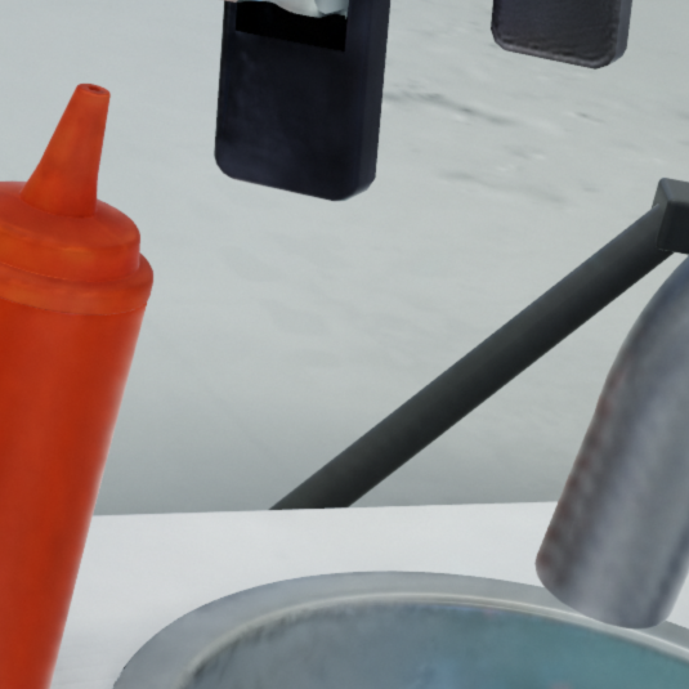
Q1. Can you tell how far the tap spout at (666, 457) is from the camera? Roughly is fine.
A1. About 0.41 meters

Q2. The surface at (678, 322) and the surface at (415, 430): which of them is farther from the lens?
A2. The surface at (415, 430)

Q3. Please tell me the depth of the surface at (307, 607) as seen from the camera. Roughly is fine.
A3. About 0.59 meters

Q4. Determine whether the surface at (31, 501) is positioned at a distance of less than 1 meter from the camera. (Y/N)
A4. Y

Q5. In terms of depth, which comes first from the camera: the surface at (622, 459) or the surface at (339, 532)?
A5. The surface at (622, 459)

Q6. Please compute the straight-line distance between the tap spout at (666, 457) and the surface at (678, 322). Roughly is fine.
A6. About 0.02 meters

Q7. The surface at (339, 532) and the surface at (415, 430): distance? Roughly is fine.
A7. About 0.42 meters

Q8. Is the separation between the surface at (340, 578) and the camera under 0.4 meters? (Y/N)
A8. N

